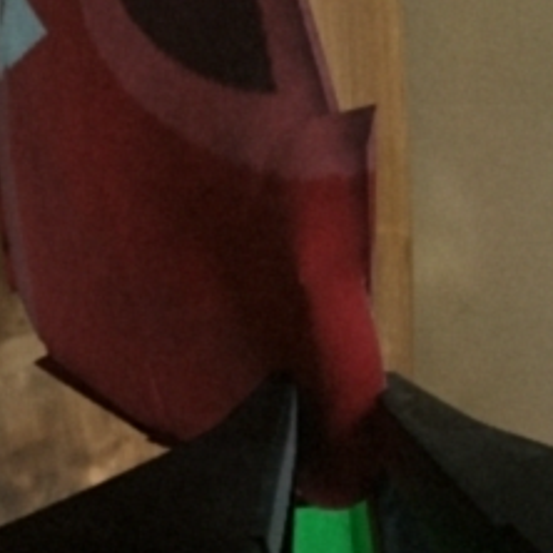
[request] Distance of pixel [447, 342] relative to pixel [175, 125]? (in mm) Return JSON.
[reply] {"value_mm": 529}
[request] distance from camera to pixel [175, 125]? (in mm) Return JSON.
[reply] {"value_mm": 117}
[request] Say how much deeper pixel [105, 200] sits than pixel [203, 125]. (in mm) Return JSON.
[reply] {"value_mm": 26}
[request] distance from camera to pixel [447, 342]? (in mm) Return JSON.
[reply] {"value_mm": 595}
